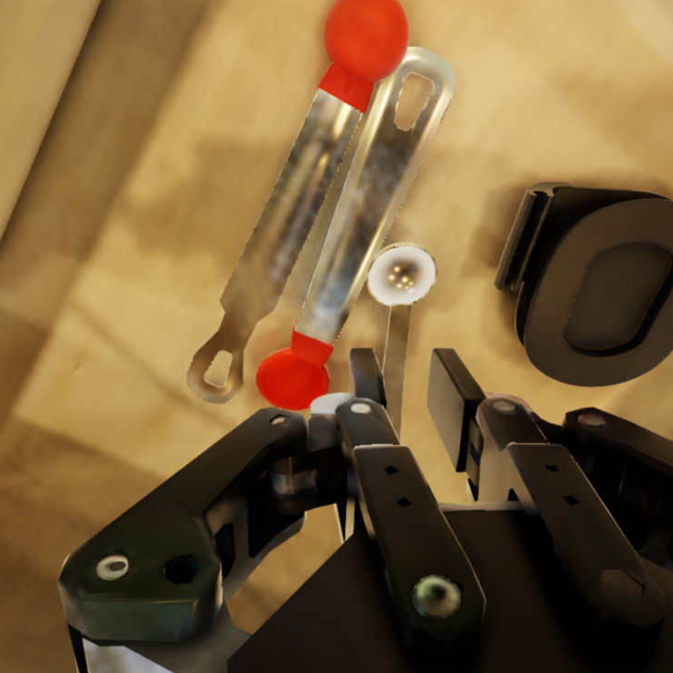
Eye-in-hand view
<question>From this vantage point, how far off is pixel (42, 113), in centimeters?</question>
<answer>approximately 13.7 cm</answer>
<question>Give me the range from the camera to the black lid @ (612, 244). (in centimeters)</question>
<answer>approximately 15.5 cm</answer>
<question>Of pixel (496, 457) and pixel (261, 271), which is a longer way from the camera?</question>
<answer>pixel (261, 271)</answer>
<question>Please determine how far apart the black lid @ (612, 244) and pixel (224, 514) are. (in centimeters)</question>
<answer>approximately 12.9 cm</answer>
